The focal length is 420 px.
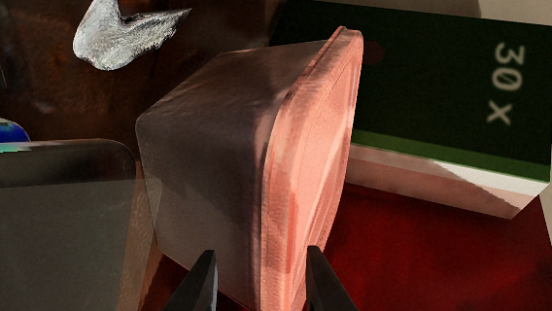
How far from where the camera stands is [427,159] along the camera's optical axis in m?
0.213

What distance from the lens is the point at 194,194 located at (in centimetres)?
14.3

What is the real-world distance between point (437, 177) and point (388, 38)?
0.088m

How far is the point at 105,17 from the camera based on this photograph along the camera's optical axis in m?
0.119

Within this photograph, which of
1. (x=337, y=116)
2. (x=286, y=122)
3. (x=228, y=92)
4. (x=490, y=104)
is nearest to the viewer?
(x=286, y=122)

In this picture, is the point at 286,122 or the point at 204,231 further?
the point at 204,231

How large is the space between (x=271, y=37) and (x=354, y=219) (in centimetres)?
12.5

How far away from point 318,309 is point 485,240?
178 mm

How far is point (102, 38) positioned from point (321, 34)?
16.8cm

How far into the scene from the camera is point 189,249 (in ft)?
0.536

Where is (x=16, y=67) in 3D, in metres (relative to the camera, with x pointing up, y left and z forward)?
(0.021, 0.062, 0.099)

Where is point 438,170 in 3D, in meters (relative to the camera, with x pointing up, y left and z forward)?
(-0.008, -0.085, 0.218)

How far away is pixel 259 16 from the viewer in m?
0.241

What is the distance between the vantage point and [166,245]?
173 millimetres

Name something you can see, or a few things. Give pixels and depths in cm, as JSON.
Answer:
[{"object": "crumpled white scrap", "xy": [108, 33], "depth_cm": 11.8}, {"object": "black phone", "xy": [62, 155], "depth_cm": 8.0}]

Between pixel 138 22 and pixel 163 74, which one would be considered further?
pixel 163 74

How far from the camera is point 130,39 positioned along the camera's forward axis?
12.5cm

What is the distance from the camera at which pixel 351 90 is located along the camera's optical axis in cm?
20.0
